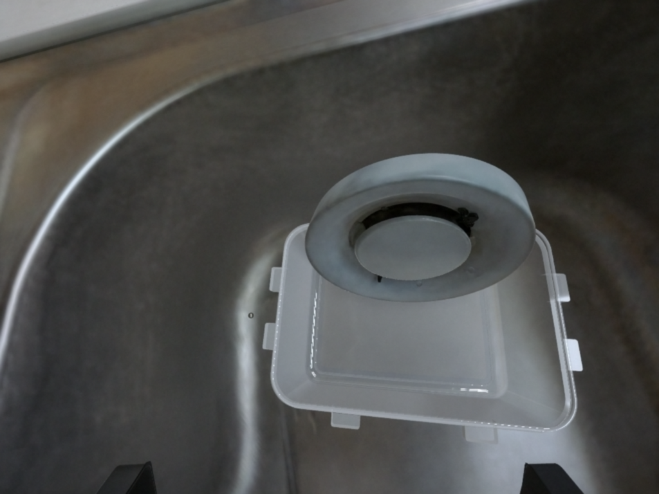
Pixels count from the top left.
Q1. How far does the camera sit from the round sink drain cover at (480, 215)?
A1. 17.1 centimetres

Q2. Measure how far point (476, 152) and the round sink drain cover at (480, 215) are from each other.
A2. 8.3 centimetres

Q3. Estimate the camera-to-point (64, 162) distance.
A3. 13.6 centimetres

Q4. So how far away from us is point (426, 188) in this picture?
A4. 14.4 centimetres

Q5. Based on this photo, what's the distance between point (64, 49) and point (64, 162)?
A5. 6.0 centimetres

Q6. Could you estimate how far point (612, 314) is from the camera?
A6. 23.1 centimetres

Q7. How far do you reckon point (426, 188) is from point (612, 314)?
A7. 21.5 centimetres

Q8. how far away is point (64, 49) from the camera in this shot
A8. 14.5 centimetres

